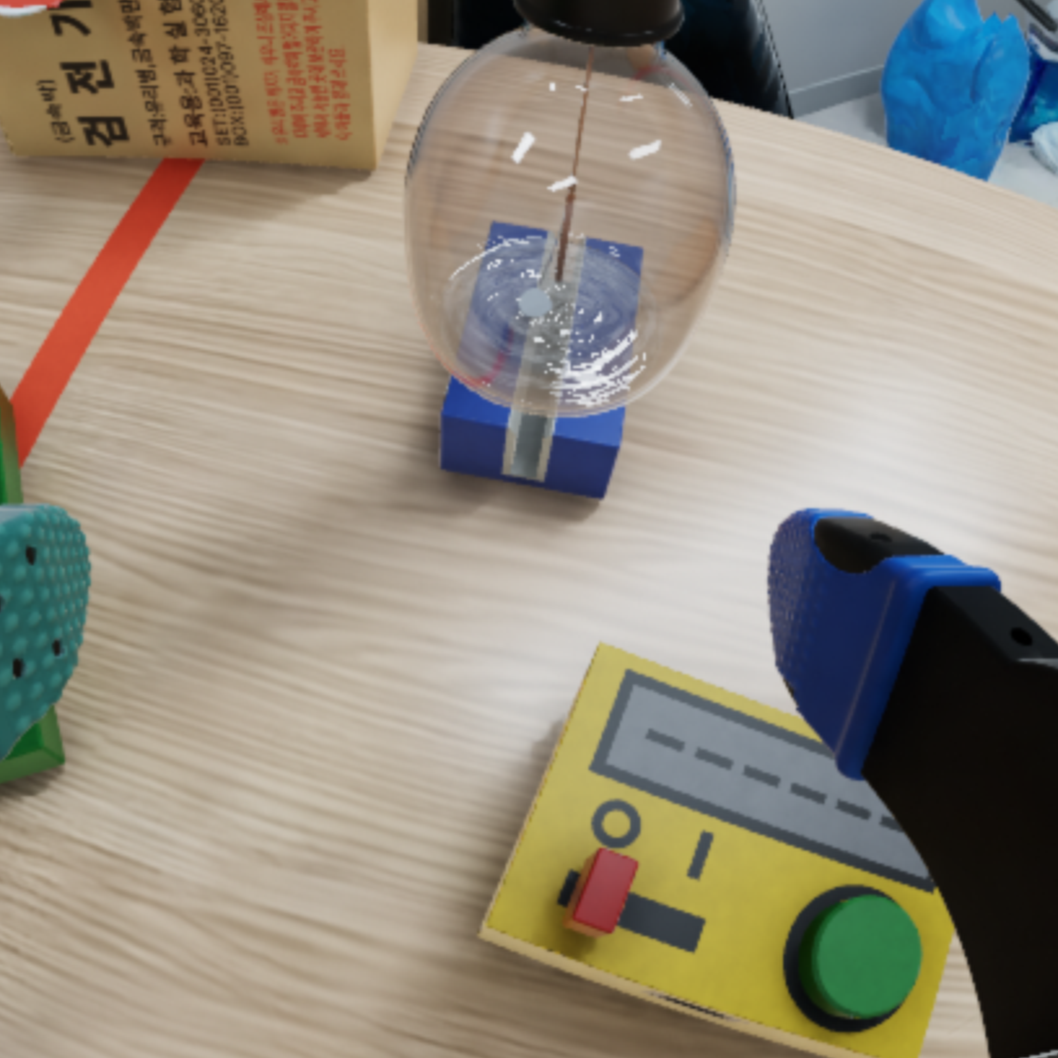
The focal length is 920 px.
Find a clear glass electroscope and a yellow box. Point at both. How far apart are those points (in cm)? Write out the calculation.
Clear glass electroscope: at (514, 221), depth ~ 19.4 cm
Yellow box: at (805, 893), depth ~ 18.3 cm
Difference across the image ~ 16.1 cm
Depth difference = 19.4 - 18.3 = 1.1 cm
Distance = sqrt(difference across the image**2 + depth difference**2) = sqrt(16.1**2 + 1.1**2) = 16.1 cm
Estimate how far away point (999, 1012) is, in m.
0.076
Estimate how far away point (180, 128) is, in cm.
33.7
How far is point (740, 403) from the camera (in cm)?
30.1
